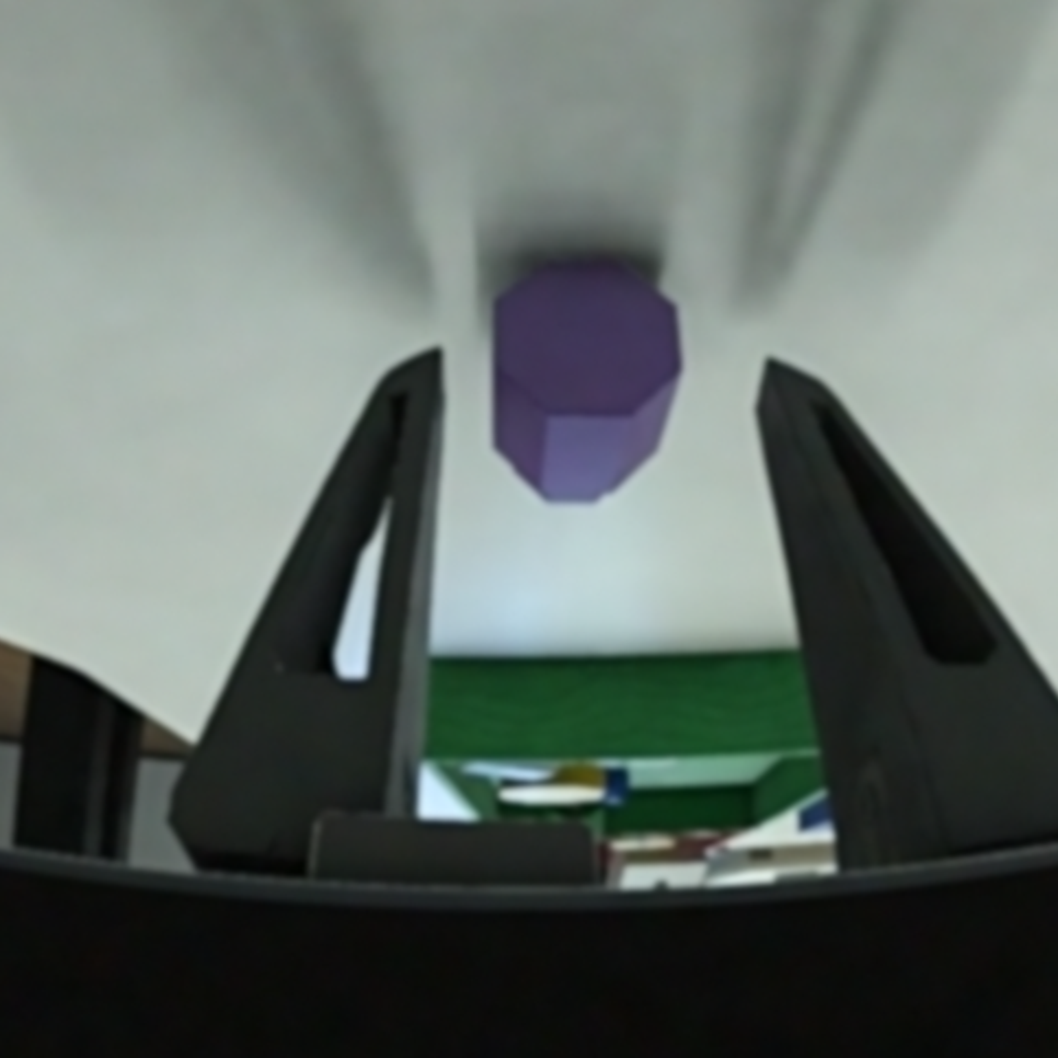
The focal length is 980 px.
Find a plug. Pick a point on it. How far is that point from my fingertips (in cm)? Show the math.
Where the fingertips would meet: pixel (608, 390), depth ≈ 12.5 cm
Plug: pixel (610, 364), depth ≈ 11.6 cm
Forward = object depth - fingertip depth = 11.6 - 12.5 = -0.9 cm
Right of the fingertips ≈ 0.0 cm
Down from the fingertips ≈ -0.3 cm
Total distance = √(forward² + right² + down²) = √((-0.9)² + 0.0² + (-0.3)²) = 0.9 cm
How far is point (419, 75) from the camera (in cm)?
9.7
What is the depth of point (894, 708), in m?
0.08
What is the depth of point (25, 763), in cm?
45.6
